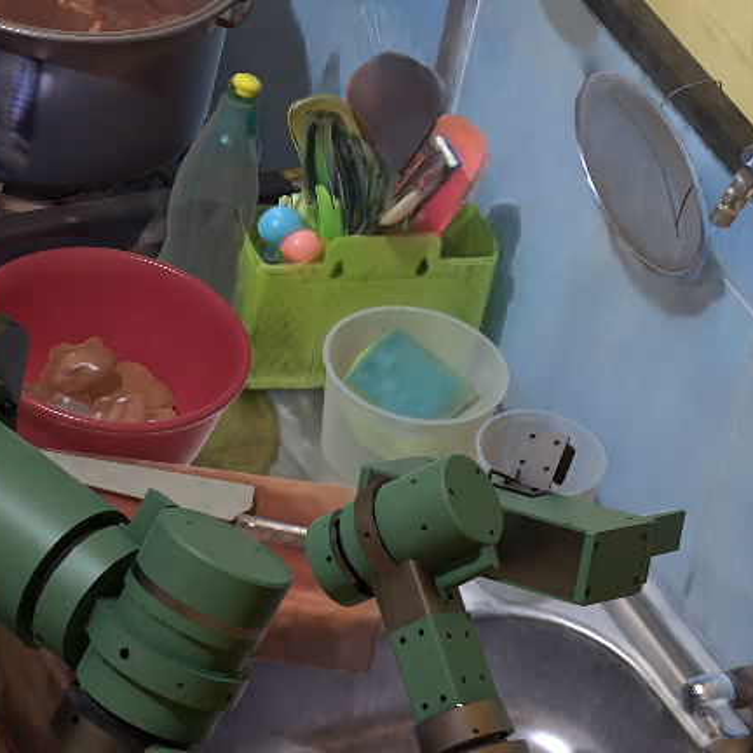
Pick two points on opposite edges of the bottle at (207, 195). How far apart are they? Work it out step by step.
Real size ≈ 6.0 cm
Opposite edges: (172, 188), (256, 207)
Size in pixels = sqrt((256 - 172)^2 + (207 - 188)^2) = 86 px
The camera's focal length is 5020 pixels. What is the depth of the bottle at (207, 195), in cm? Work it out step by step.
Depth = focal length * real size / size in pixels = 5020 * 6.0 / 86 = 350.2 cm
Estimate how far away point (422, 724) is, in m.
2.64
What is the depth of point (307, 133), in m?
3.54
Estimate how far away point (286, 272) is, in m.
3.53
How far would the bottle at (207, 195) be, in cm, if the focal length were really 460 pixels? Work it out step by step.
Depth = focal length * real size / size in pixels = 460 * 6.0 / 86 = 32.1 cm
